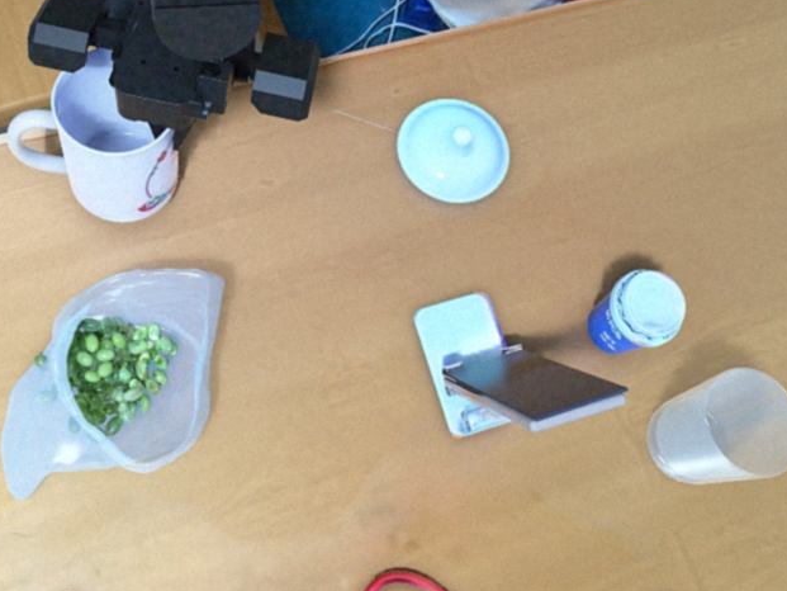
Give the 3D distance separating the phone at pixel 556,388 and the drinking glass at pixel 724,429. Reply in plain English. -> The distance is about 22 cm.
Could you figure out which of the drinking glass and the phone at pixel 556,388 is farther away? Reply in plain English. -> Farther: the drinking glass
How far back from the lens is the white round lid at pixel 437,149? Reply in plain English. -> 82 cm or so.
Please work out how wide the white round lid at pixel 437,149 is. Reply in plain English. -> About 10 cm, judging by the image.
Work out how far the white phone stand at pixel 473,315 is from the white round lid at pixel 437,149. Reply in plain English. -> My estimate is 15 cm.
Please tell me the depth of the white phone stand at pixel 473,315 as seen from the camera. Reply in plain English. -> About 79 cm from the camera.
